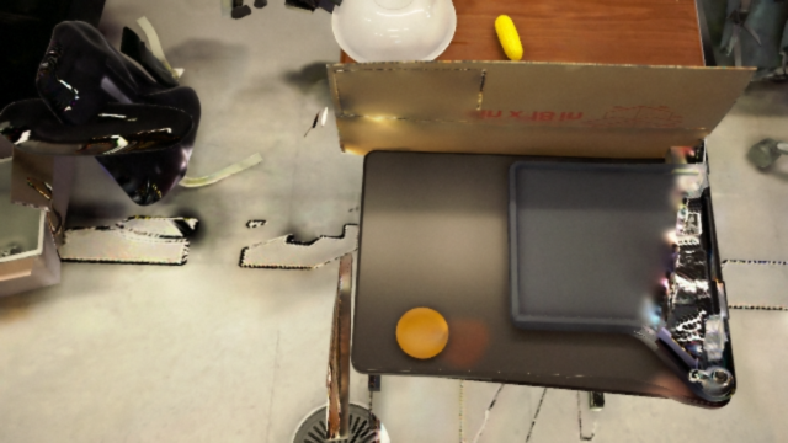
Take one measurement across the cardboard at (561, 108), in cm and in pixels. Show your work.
True span: about 60.1 cm
Edges: (333, 106), (729, 110)
Apparent span = sqrt((729 - 333)^2 + (110 - 106)^2) = 396 px
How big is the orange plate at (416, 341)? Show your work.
True span: about 7.8 cm
Edges: (422, 307), (422, 358)
Apparent span = 358 - 307 = 51 px
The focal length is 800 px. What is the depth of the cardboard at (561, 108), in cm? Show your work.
Depth = focal length * true span / apparent span = 800 * 60.1 / 396 = 121.4 cm
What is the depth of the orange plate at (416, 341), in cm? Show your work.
Depth = focal length * true span / apparent span = 800 * 7.8 / 51 = 122.4 cm
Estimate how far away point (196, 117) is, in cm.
209.3
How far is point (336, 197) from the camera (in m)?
2.070
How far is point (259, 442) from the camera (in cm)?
181.8
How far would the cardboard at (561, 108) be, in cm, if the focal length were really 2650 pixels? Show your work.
Depth = focal length * true span / apparent span = 2650 * 60.1 / 396 = 402.2 cm
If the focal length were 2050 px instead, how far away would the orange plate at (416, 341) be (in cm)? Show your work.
Depth = focal length * true span / apparent span = 2050 * 7.8 / 51 = 313.5 cm
